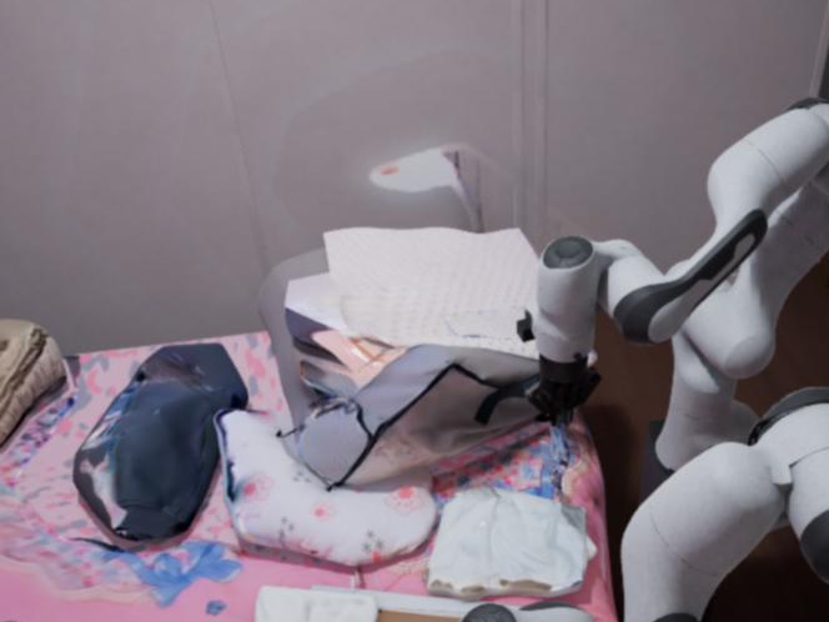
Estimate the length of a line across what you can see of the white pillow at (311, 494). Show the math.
True size ~ 40.8 cm
Edge pixels: (221, 459), (426, 538)
Size in the image = sqrt((426 - 221)**2 + (538 - 459)**2) = 220 px
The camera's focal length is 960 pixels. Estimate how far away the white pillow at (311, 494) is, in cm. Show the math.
Depth = focal length * true size / size in the image = 960 * 40.8 / 220 = 178.0 cm
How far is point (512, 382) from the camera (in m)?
1.726
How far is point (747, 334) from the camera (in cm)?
151.8
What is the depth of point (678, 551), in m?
0.957
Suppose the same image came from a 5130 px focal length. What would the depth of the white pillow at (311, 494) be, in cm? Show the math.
Depth = focal length * true size / size in the image = 5130 * 40.8 / 220 = 951.4 cm
